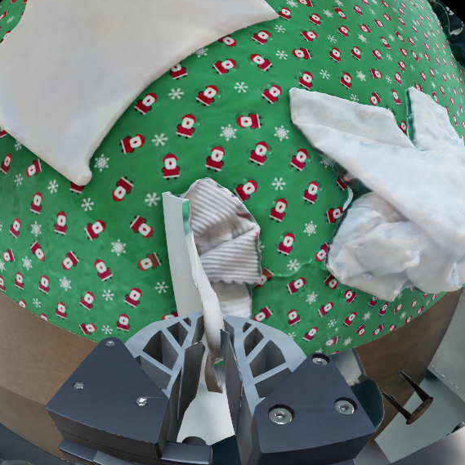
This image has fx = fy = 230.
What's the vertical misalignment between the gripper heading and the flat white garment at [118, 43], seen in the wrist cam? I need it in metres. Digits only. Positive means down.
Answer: -0.222
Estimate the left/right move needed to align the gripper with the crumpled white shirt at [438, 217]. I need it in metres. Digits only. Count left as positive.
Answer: -0.189
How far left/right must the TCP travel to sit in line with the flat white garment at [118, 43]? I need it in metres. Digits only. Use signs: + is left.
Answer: 0.091
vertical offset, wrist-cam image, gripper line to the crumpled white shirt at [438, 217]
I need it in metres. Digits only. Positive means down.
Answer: -0.065
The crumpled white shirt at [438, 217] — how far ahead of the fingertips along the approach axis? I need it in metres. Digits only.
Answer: 0.030
